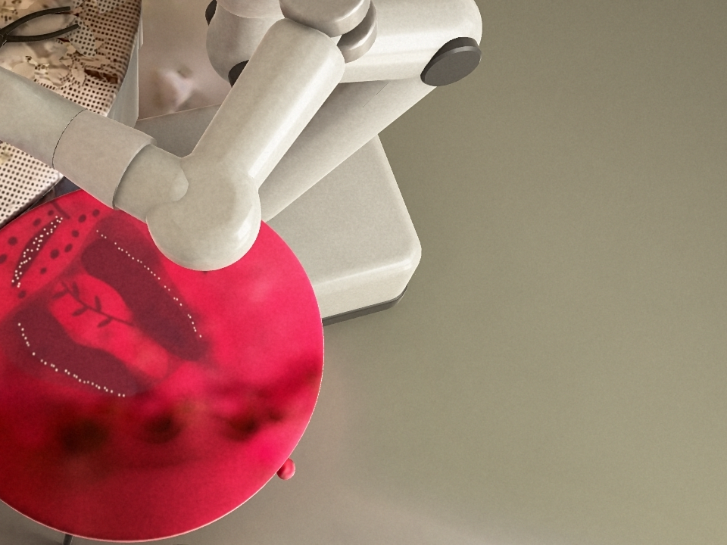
| camera distance difference the spot at pixel [169, 56] vs the black pliers located at [1, 38] | 3 ft |
| camera distance difference the spot at pixel [341, 364] vs the spot at pixel [80, 158] | 4 ft |
| camera distance difference the spot at pixel [631, 37] vs the spot at pixel [107, 482] | 5 ft |
| the spot at pixel [385, 202] depth | 7 ft |
